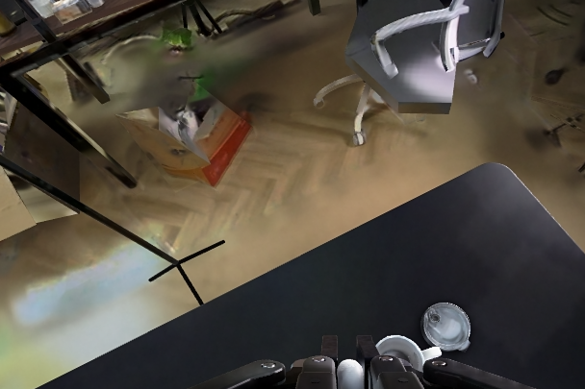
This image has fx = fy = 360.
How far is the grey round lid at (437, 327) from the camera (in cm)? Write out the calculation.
Actual size ≈ 9.4 cm
Edge pixels: (420, 327), (470, 327)
Size in pixels = 470 − 420 = 50 px
Distance from the camera = focal length × actual size ÷ size in pixels = 360 × 9.4 ÷ 50 = 67.7 cm
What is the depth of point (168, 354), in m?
0.76
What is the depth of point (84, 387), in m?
0.75
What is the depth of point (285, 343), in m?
0.74
